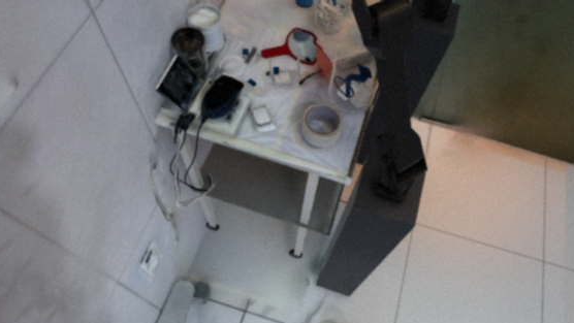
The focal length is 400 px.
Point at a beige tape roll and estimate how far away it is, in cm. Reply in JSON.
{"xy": [313, 138], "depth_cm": 90.2}
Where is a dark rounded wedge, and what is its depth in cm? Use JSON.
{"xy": [222, 89], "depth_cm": 91.2}
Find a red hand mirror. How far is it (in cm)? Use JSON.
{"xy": [301, 45], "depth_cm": 105.6}
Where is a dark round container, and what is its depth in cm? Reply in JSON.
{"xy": [190, 43], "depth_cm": 95.3}
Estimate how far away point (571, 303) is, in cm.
163.4
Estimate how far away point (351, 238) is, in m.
1.036
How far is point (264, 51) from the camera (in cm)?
103.7
